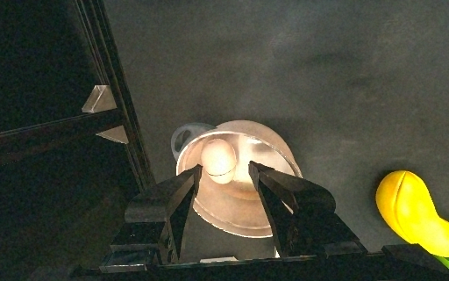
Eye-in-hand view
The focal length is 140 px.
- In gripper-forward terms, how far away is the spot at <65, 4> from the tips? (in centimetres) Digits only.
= 7.6
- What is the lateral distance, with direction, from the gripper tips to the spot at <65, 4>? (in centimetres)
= left by 16.3
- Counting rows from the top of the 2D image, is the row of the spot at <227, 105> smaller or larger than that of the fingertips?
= Smaller
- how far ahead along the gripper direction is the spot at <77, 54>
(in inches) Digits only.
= 2.7
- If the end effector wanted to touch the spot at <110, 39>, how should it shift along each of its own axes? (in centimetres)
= left by 13.0; up by 12.1; forward by 7.9
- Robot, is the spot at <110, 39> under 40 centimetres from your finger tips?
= Yep
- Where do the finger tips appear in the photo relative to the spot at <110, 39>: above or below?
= Below
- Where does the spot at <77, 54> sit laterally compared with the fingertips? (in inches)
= left by 6.4
